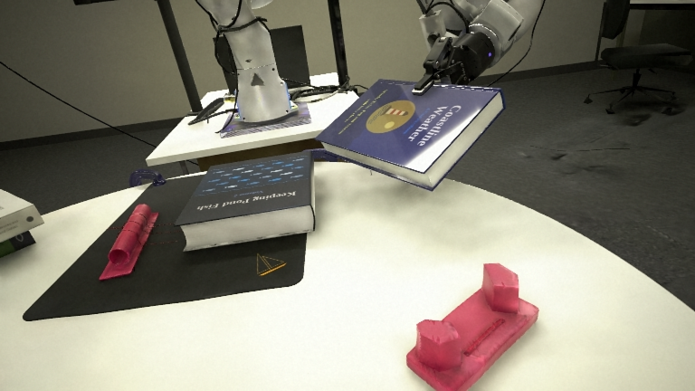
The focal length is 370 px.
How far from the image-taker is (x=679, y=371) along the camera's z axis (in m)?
0.314

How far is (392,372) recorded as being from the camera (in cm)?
34.8

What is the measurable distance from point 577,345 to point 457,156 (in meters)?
0.266

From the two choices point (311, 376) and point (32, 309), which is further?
point (32, 309)

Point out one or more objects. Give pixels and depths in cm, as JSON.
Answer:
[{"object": "dark book", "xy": [253, 198], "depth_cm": 59.8}, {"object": "black mat", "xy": [243, 268], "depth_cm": 51.9}, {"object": "blue book", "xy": [380, 125], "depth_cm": 60.6}, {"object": "pink bracket", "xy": [481, 315], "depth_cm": 37.5}, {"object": "pink half tube", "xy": [138, 232], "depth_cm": 61.4}]

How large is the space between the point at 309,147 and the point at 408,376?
2.902ft

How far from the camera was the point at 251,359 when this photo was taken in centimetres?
38.2

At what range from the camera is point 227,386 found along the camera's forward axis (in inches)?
14.10

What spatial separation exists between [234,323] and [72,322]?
0.713ft

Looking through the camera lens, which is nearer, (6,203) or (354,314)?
(354,314)

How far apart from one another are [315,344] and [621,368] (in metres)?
0.277

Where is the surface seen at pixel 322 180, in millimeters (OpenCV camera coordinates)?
(-50, -30, 751)

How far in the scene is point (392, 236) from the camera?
544 millimetres

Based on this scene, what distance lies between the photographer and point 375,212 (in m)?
0.613

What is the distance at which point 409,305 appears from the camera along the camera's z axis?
16.54 inches

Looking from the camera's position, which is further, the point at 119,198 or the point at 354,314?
the point at 119,198

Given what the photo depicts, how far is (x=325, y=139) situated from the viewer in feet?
2.139

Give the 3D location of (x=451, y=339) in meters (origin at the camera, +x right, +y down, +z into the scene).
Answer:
(0.086, 0.120, 0.313)
